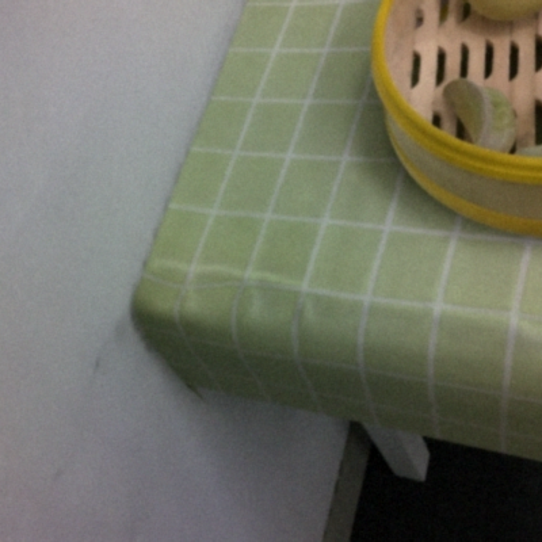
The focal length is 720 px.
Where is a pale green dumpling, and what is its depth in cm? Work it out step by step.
Pixel: (468, 103)
Endpoints: (462, 78), (509, 150)
Apparent size = √((509 - 462)² + (150 - 78)²) = 86 px
Real size ≈ 4.7 cm
Distance = focal length · real size / apparent size = 720 · 4.7 / 86 = 39.3 cm
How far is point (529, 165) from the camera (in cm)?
34.4
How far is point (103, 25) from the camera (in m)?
0.43
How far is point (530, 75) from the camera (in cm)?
41.2
